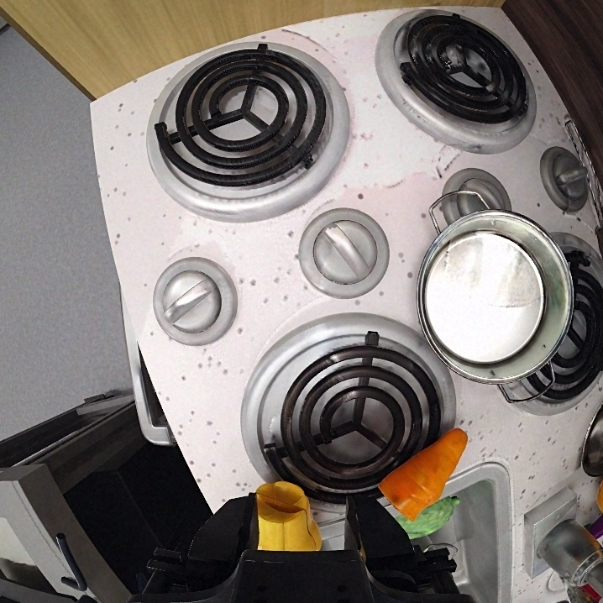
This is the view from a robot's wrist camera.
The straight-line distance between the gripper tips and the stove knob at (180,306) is 5 in.
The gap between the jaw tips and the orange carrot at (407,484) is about 3 in.
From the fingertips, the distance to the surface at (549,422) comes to 8 in.
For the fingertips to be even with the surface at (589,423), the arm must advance 3 in.
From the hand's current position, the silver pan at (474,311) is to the right.
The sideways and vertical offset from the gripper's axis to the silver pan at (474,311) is 4 in right and 3 in up.
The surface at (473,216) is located 7 in from the end effector's fingertips.
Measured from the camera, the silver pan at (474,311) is 7 in away.
